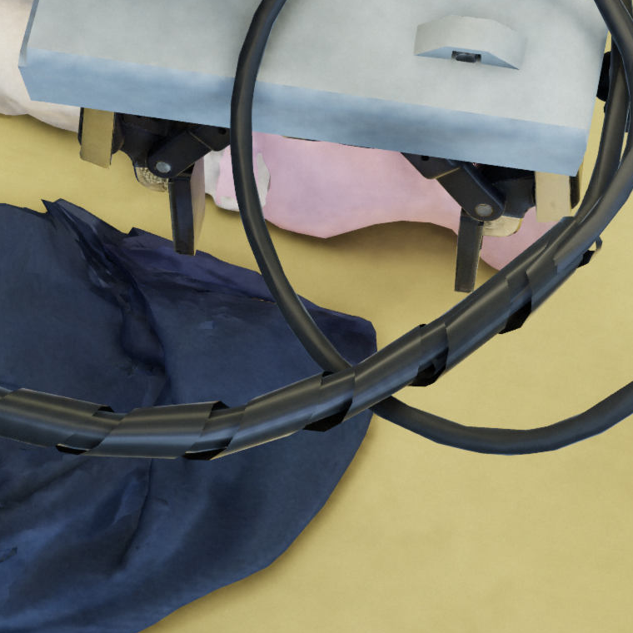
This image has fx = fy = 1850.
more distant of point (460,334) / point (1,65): point (1,65)
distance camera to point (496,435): 36.7 cm
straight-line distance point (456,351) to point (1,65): 48.5 cm
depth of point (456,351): 38.0 cm
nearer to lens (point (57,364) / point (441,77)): point (441,77)
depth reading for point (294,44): 42.5 cm
